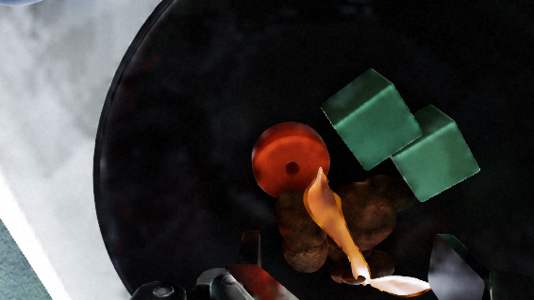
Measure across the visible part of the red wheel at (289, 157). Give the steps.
Actual size ≈ 3.2 cm
Endpoints: (252, 166), (327, 150)
Apparent size = √((327 - 252)² + (166 - 150)²) = 77 px
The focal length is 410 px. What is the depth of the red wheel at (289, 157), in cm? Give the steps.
Distance from the camera = focal length · actual size / apparent size = 410 · 3.2 / 77 = 17.0 cm
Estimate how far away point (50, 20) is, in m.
0.188
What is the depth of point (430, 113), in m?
0.168
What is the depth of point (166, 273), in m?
0.165
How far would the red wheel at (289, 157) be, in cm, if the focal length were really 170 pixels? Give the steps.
Distance from the camera = focal length · actual size / apparent size = 170 · 3.2 / 77 = 7.1 cm
